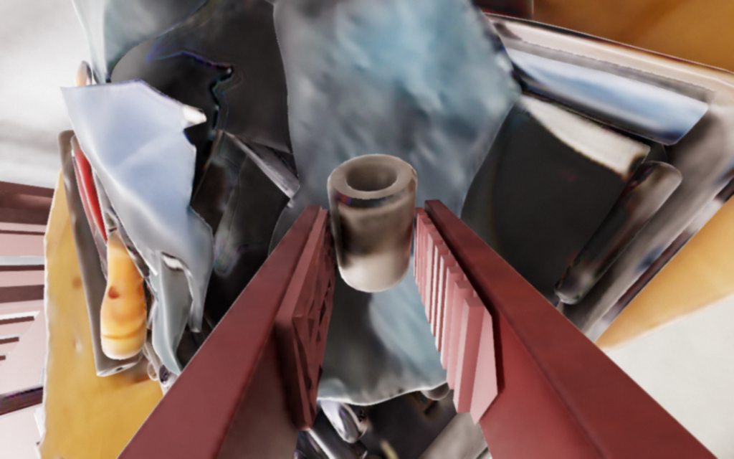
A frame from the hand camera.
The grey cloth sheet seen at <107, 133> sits 15.5 centimeters from the camera.
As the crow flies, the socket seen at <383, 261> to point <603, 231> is 9.8 centimeters.
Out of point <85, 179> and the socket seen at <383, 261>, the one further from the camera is point <85, 179>.
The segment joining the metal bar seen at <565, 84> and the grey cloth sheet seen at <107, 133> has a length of 22.8 centimeters.
